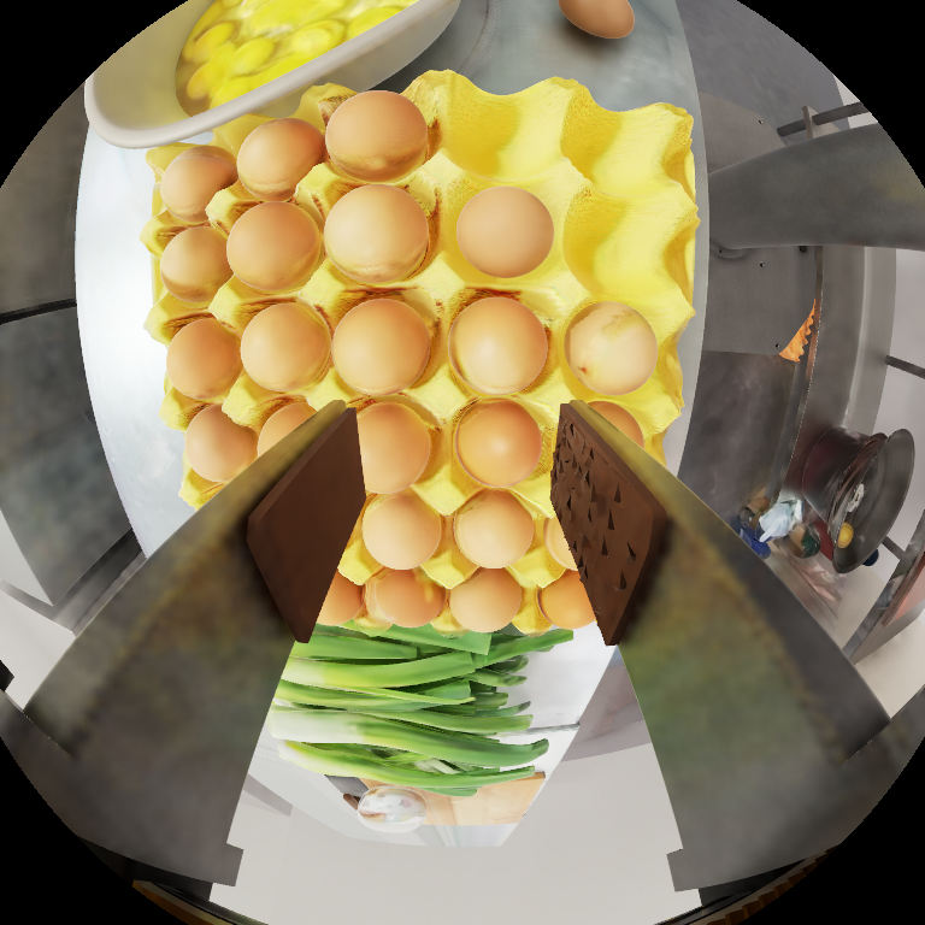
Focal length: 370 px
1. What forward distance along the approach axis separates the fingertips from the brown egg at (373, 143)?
0.063 m
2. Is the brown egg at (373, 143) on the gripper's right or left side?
left
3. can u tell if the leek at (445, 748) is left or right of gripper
left
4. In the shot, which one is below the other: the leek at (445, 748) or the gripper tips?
the leek at (445, 748)
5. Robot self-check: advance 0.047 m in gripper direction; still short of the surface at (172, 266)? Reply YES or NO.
YES
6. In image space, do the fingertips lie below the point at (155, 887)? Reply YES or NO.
NO
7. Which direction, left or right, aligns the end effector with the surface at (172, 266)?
left
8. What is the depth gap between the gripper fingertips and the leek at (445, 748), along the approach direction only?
0.034 m
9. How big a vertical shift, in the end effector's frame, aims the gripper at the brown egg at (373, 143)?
up 0.103 m
